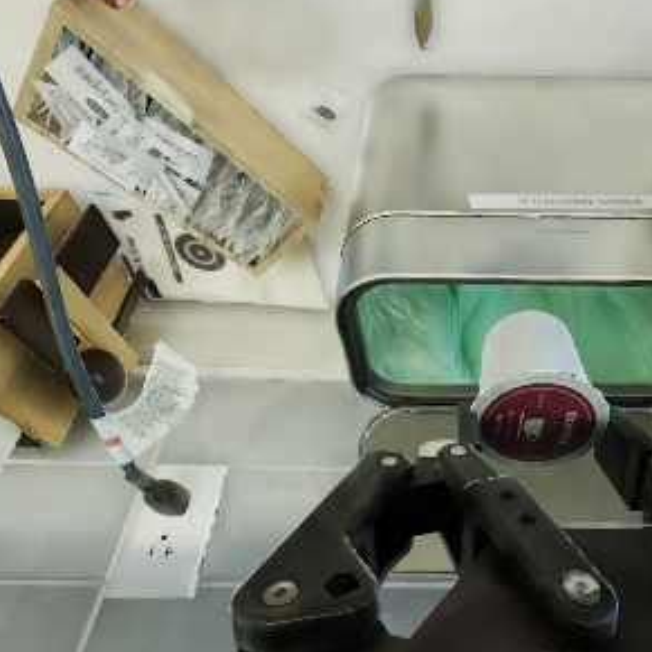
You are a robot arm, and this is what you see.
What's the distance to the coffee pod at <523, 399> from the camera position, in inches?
5.3 in

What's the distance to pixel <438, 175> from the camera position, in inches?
10.5 in

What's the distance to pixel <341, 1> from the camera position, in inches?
13.5 in

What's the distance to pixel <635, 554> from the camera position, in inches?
2.6 in

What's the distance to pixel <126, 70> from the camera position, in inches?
13.6 in

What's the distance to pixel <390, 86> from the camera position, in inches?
13.9 in

